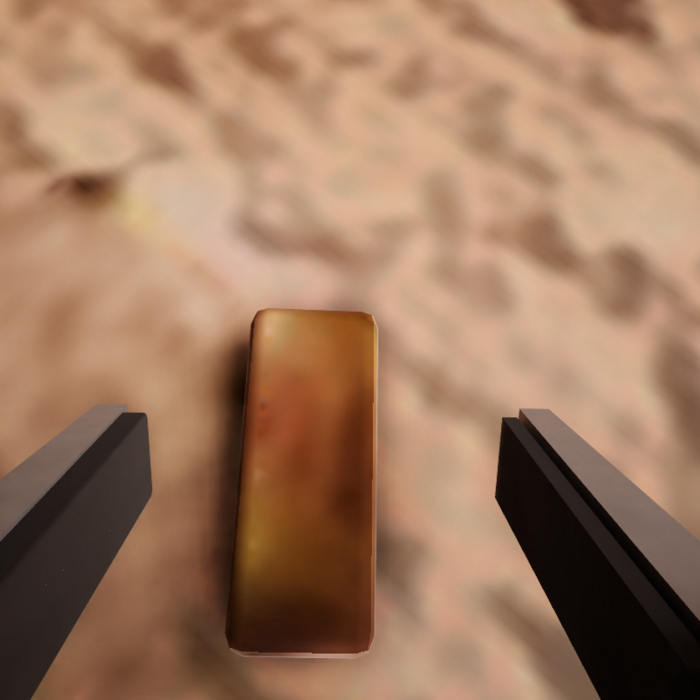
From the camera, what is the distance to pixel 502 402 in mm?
112

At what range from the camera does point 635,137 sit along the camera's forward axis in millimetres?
134

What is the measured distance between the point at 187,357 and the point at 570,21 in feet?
0.39

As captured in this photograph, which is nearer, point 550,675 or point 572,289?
point 550,675

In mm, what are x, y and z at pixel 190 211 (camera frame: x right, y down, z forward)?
(-33, -28, 122)

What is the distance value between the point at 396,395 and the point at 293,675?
5.0 centimetres

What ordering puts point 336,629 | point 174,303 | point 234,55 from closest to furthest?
point 336,629, point 174,303, point 234,55

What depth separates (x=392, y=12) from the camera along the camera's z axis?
142 mm

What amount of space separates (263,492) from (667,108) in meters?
0.12

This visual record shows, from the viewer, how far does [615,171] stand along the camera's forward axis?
130mm

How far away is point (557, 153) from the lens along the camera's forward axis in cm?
13.1

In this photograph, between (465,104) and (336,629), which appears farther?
(465,104)

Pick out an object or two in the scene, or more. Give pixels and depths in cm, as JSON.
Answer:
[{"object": "small yellow brown block", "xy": [304, 543], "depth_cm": 8.8}]

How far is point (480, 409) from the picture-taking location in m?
0.11

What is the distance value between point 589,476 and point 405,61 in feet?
0.36

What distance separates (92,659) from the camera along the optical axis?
0.312 feet

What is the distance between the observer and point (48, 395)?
0.356ft

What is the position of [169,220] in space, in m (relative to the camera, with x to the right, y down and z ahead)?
(-0.036, -0.026, 0.121)
